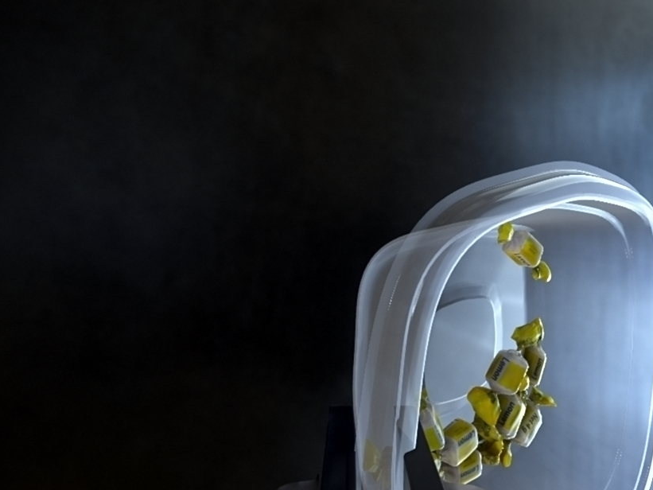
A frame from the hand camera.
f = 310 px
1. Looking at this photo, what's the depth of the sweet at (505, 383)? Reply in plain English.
I'd say 15.5 cm.
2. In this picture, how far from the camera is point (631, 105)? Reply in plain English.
Roughly 25.4 cm from the viewpoint.
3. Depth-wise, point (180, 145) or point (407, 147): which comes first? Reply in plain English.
point (180, 145)
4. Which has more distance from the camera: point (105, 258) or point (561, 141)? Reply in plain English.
Point (561, 141), I'd say.
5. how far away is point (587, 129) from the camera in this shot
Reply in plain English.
About 22.7 cm from the camera.
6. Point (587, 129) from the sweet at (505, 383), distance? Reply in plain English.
That's roughly 21.8 cm.
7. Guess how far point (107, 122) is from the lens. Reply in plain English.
Its depth is about 10.9 cm.
